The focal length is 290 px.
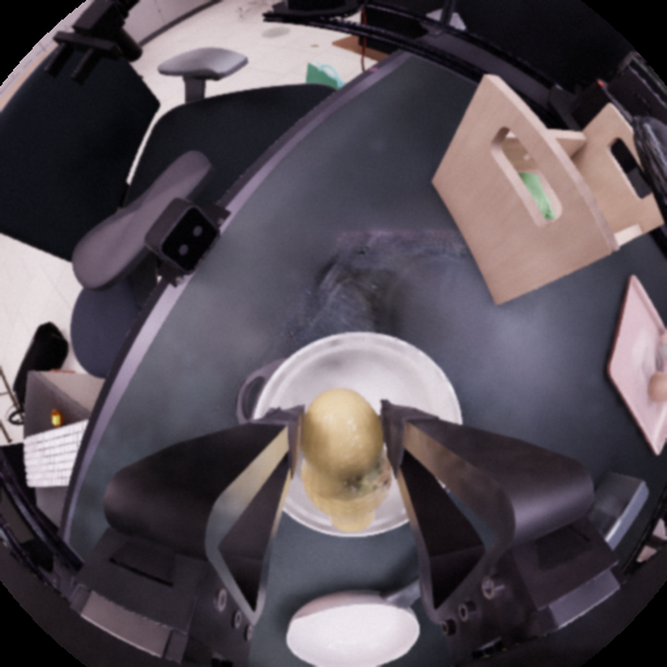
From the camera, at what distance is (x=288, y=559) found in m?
0.187

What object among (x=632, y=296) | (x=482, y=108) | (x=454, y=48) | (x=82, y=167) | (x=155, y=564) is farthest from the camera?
(x=82, y=167)

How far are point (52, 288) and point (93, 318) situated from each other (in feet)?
3.599

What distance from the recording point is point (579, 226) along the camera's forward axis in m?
0.105

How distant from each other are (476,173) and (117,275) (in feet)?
1.428

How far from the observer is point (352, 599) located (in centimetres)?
15.8

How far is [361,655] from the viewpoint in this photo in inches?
6.06

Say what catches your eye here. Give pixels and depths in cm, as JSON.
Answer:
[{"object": "white pan", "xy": [349, 640], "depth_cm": 16.9}, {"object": "pink tray", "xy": [633, 361], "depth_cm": 20.6}]

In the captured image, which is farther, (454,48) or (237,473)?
(454,48)

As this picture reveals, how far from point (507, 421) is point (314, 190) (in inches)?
10.17

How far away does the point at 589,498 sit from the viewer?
0.029m

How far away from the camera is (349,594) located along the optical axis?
16.5cm

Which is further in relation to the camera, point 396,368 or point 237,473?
point 396,368

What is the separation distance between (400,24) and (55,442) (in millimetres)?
1197

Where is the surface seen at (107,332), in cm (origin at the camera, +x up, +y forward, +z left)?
(0.1, 50.2, 50.7)

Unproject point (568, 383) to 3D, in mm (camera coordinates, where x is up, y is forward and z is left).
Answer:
(-48, 207, -226)

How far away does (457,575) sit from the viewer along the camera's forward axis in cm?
4.9

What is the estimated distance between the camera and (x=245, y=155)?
47.5cm
